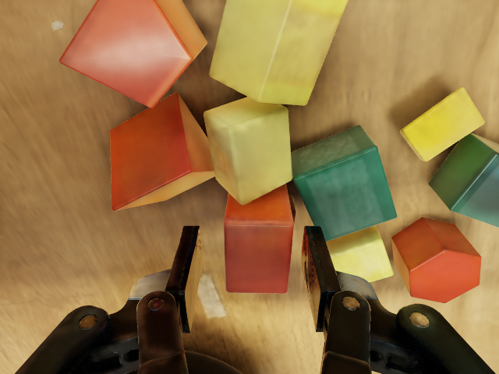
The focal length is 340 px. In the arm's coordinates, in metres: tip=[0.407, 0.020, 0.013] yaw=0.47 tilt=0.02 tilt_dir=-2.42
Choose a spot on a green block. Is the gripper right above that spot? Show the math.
Green block: at (337, 196)
Going straight down, the gripper lands at: (252, 211)
Gap right in the picture ≈ 0.038 m
Gap up in the picture ≈ 0.015 m
Picture right, in the arm's axes = (cos(yaw), sin(yaw)) = (cos(0.47), sin(0.47)) = (0.892, 0.453)
Picture up, in the arm's axes = (-sin(yaw), cos(yaw)) = (-0.453, 0.892)
Move = gap right × picture right + gap up × picture up = 0.038 × (0.892, 0.453) + 0.015 × (-0.453, 0.892) = (0.027, 0.031) m
Target = tip + move = (0.407, 0.020) + (0.027, 0.031) = (0.434, 0.051) m
Length of the move = √(0.027² + 0.031²) = 0.041 m
Lined up (within 0.02 m)? 0.041 ≥ 0.02, so no
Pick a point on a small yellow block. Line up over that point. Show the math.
Small yellow block: at (458, 118)
Going straight down, the gripper lands at: (252, 211)
Gap right in the picture ≈ 0.086 m
Gap up in the picture ≈ 0.050 m
Picture right, in the arm's axes = (cos(yaw), sin(yaw)) = (cos(0.47), sin(0.47)) = (0.892, 0.453)
Picture up, in the arm's axes = (-sin(yaw), cos(yaw)) = (-0.453, 0.892)
Move = gap right × picture right + gap up × picture up = 0.086 × (0.892, 0.453) + 0.050 × (-0.453, 0.892) = (0.054, 0.084) m
Target = tip + move = (0.407, 0.020) + (0.054, 0.084) = (0.461, 0.104) m
Length of the move = √(0.054² + 0.084²) = 0.100 m
Already lined up (within 0.02 m)? 0.100 ≥ 0.02, so no
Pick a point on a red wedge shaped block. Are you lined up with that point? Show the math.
Red wedge shaped block: at (165, 159)
Going straight down, the gripper lands at: (252, 211)
Gap right in the picture ≈ -0.036 m
Gap up in the picture ≈ 0.035 m
Picture right, in the arm's axes = (cos(yaw), sin(yaw)) = (cos(0.47), sin(0.47)) = (0.892, 0.453)
Picture up, in the arm's axes = (-sin(yaw), cos(yaw)) = (-0.453, 0.892)
Move = gap right × picture right + gap up × picture up = -0.036 × (0.892, 0.453) + 0.035 × (-0.453, 0.892) = (-0.048, 0.015) m
Target = tip + move = (0.407, 0.020) + (-0.048, 0.015) = (0.359, 0.035) m
Length of the move = √((-0.048)² + 0.015²) = 0.050 m
Lined up (within 0.02 m)? 0.050 ≥ 0.02, so no
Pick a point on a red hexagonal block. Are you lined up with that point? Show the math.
Red hexagonal block: at (450, 266)
Going straight down, the gripper lands at: (252, 211)
Gap right in the picture ≈ 0.100 m
Gap up in the picture ≈ -0.025 m
Picture right, in the arm's axes = (cos(yaw), sin(yaw)) = (cos(0.47), sin(0.47)) = (0.892, 0.453)
Picture up, in the arm's axes = (-sin(yaw), cos(yaw)) = (-0.453, 0.892)
Move = gap right × picture right + gap up × picture up = 0.100 × (0.892, 0.453) + (-0.025) × (-0.453, 0.892) = (0.101, 0.023) m
Target = tip + move = (0.407, 0.020) + (0.101, 0.023) = (0.508, 0.043) m
Length of the move = √(0.101² + 0.023²) = 0.104 m
Lined up (within 0.02 m)? 0.104 ≥ 0.02, so no
